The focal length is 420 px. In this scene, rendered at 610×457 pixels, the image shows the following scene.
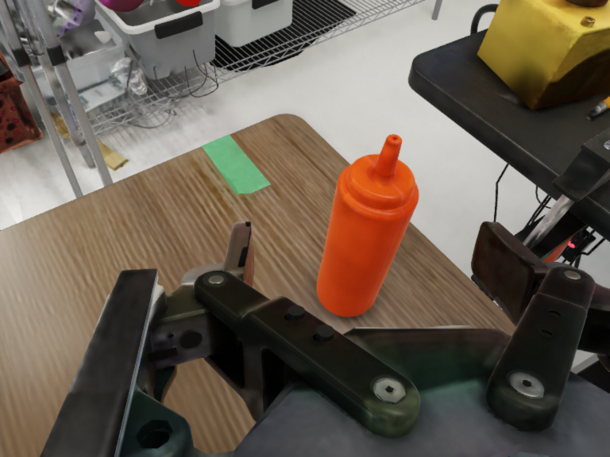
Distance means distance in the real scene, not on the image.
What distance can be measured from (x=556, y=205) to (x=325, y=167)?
147 mm

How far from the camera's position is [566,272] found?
12.1 centimetres

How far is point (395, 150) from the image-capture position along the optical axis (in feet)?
0.523

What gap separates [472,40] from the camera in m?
0.351

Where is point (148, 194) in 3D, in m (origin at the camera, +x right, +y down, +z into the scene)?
(-0.105, -0.023, 0.285)

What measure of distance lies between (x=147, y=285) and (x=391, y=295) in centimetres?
16.6

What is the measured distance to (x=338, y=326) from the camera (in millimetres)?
233

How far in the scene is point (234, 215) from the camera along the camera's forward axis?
0.276 m

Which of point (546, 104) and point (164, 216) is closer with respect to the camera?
point (164, 216)

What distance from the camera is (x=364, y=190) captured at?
0.167 meters

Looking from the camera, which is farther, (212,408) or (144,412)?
(212,408)

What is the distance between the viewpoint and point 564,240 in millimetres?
294

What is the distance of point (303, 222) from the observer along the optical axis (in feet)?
0.900

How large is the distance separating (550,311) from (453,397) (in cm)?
3.5

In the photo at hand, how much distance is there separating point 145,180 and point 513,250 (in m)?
0.238

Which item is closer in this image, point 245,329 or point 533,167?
point 245,329

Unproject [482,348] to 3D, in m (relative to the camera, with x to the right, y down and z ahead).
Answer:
(0.040, 0.027, 0.096)
